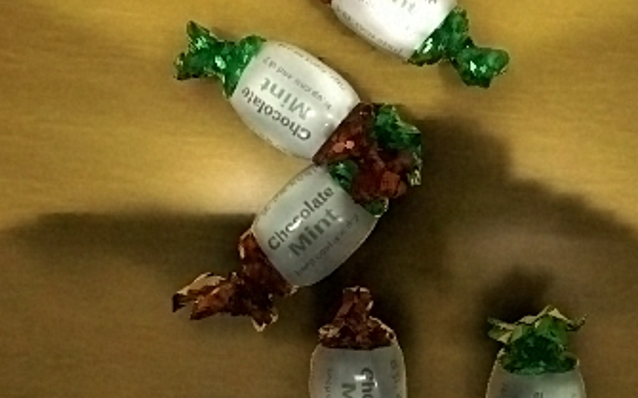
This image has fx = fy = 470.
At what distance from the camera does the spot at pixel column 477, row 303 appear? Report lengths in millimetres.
Approximately 104 mm.
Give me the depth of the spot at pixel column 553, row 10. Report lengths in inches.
Approximately 3.8 in.
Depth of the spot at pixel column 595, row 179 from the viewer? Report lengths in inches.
Approximately 3.9 in.
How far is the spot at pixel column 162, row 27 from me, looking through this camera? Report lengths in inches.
Approximately 4.2 in.
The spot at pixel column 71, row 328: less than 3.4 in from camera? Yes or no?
No.
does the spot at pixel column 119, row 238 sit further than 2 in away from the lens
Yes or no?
Yes.
